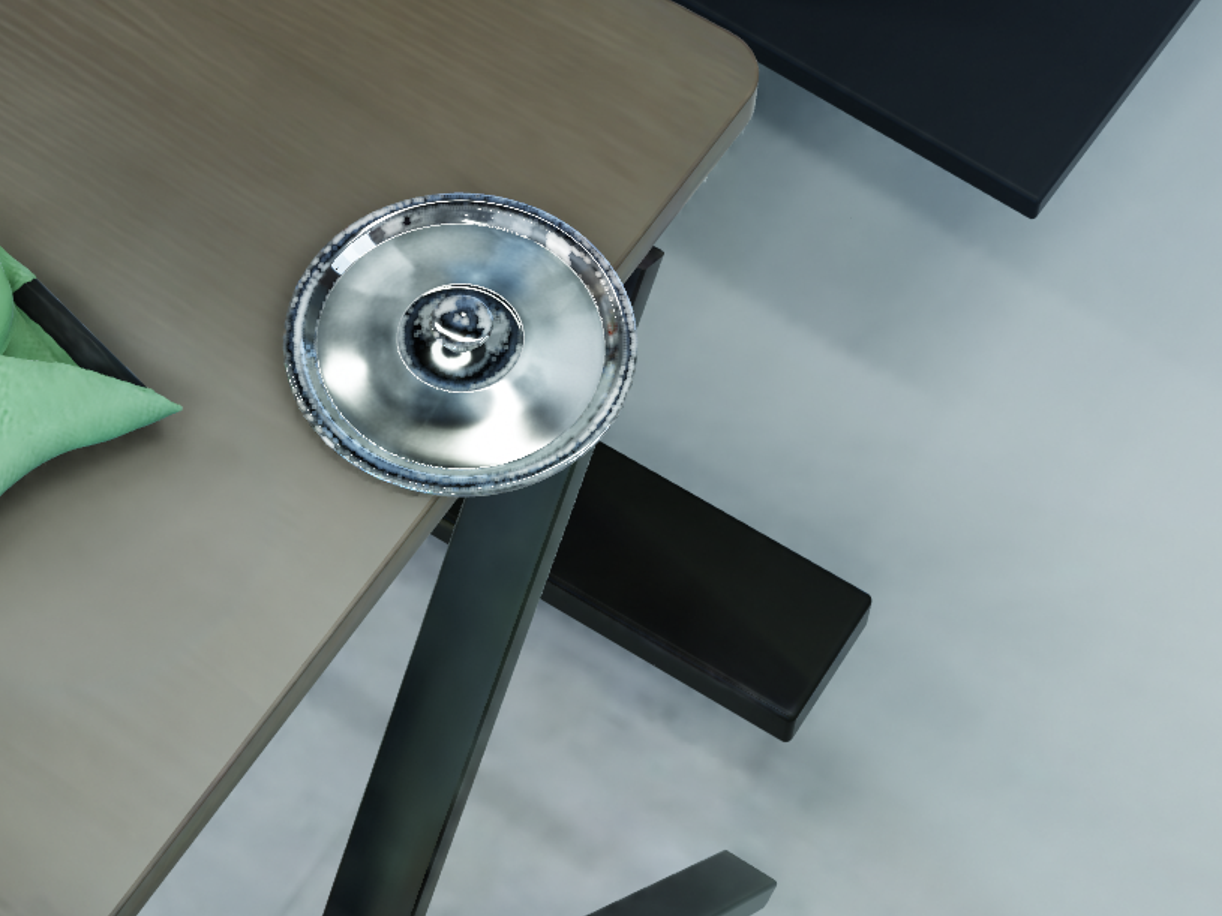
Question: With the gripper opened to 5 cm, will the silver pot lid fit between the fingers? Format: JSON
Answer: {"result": false}

